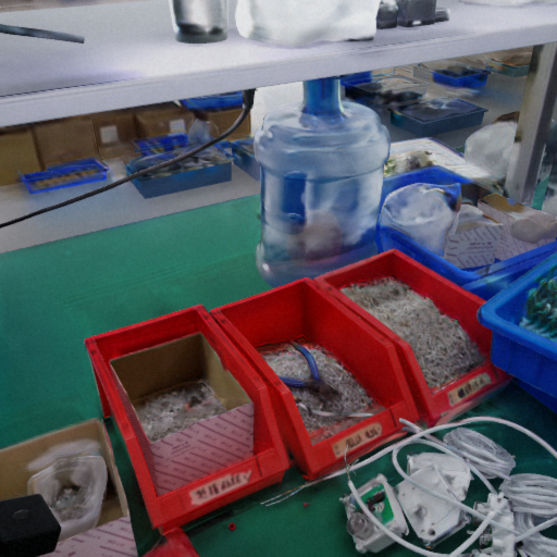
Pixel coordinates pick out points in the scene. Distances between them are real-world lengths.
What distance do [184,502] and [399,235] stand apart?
611 millimetres

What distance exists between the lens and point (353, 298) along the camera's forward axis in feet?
2.81

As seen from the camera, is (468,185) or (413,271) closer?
(413,271)

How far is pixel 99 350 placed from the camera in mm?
726

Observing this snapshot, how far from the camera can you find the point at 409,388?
72.3cm

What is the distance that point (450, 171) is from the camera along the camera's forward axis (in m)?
1.29

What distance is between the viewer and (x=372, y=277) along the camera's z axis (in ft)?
3.00

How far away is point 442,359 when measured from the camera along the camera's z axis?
78.2 cm

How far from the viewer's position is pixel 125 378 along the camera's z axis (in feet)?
2.46

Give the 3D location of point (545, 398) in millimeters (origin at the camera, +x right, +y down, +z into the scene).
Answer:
(351, 158, 790)

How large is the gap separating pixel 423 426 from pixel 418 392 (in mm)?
58

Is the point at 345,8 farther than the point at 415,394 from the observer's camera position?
No

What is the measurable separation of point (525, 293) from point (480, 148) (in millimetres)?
707

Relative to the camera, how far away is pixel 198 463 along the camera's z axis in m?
0.68

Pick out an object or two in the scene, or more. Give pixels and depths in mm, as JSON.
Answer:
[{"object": "blue tray", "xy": [441, 267], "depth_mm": 964}, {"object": "red parts bin", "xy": [168, 516], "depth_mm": 607}]

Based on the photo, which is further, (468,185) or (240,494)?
(468,185)

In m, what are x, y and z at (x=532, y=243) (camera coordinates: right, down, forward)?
(0.431, -0.060, 1.020)

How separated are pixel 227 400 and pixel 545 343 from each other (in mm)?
377
